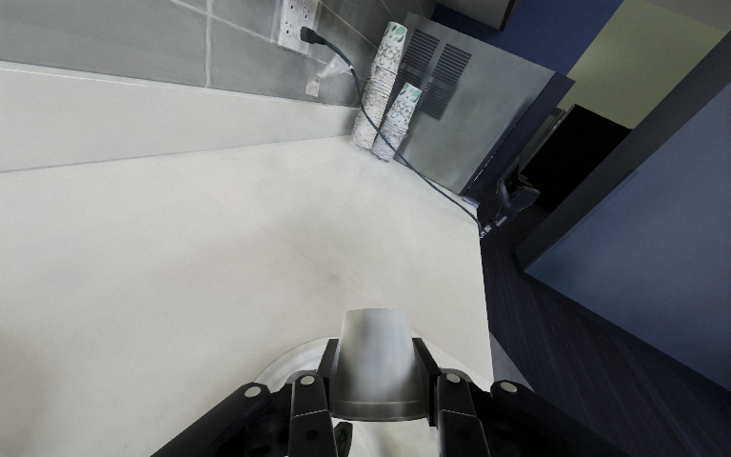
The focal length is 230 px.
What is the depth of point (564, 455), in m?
0.063
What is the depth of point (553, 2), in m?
0.928
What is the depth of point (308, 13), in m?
0.480
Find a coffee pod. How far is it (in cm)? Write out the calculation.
Pixel: (379, 342)
Edges: (338, 365), (415, 365)
Size in pixels = 415 - 338 = 77 px
Actual size ≈ 3.8 cm
Depth = focal length * actual size / size in pixels = 230 * 3.8 / 77 = 11.4 cm
